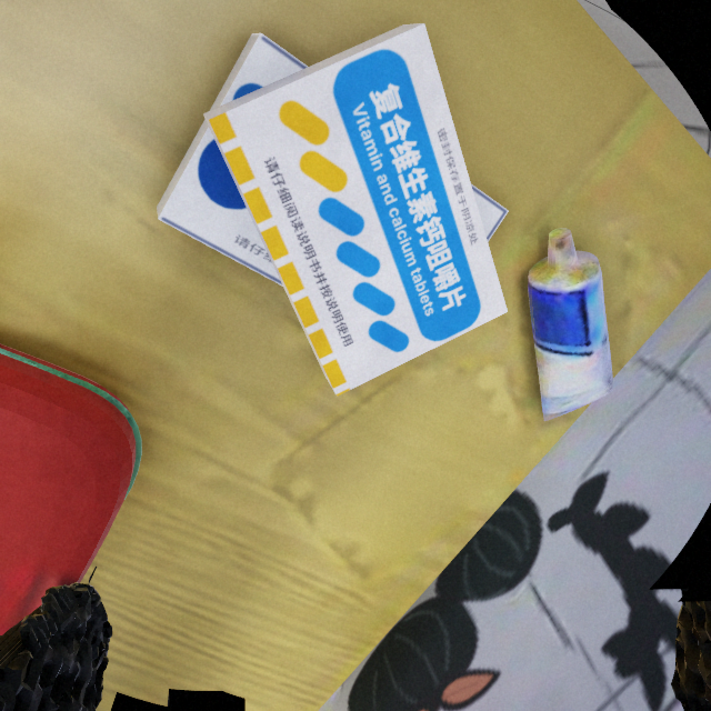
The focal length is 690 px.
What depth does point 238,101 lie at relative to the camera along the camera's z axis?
24.0 cm

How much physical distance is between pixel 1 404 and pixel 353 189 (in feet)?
0.481

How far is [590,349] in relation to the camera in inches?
13.26

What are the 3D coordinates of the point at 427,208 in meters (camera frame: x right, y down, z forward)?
(0.027, -0.056, 0.264)

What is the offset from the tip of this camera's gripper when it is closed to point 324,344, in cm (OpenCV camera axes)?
(-1.7, -4.5, 16.5)

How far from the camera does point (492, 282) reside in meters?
0.285

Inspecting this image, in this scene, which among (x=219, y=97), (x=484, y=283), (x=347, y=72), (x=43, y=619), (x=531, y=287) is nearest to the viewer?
(x=43, y=619)

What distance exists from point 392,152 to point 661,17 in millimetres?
245

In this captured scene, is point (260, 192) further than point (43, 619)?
Yes

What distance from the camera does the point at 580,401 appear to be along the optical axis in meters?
0.365

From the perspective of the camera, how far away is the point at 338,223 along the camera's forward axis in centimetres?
25.6

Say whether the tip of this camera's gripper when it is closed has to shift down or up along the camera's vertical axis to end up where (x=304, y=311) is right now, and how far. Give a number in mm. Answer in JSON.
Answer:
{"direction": "up", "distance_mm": 58}

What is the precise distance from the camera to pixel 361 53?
0.235 metres

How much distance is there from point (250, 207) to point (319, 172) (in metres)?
0.028

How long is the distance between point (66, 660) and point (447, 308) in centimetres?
21.3

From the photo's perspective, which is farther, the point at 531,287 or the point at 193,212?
the point at 531,287

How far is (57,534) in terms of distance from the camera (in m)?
0.266

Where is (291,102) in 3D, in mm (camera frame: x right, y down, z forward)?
(-22, -86, 235)

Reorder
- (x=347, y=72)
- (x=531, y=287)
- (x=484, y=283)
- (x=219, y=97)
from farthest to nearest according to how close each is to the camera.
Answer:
1. (x=531, y=287)
2. (x=484, y=283)
3. (x=219, y=97)
4. (x=347, y=72)

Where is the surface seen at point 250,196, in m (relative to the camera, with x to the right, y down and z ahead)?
(-0.037, -0.056, 0.243)

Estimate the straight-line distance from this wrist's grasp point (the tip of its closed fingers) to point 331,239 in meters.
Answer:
0.171

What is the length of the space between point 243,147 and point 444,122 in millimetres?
74

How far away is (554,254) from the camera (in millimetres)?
314

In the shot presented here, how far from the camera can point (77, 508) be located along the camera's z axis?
26.4 cm

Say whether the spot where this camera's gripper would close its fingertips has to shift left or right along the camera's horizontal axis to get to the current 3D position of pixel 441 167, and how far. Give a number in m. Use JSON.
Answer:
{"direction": "right", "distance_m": 0.027}

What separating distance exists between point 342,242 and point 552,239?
0.352 feet

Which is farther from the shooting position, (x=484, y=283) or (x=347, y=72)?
(x=484, y=283)
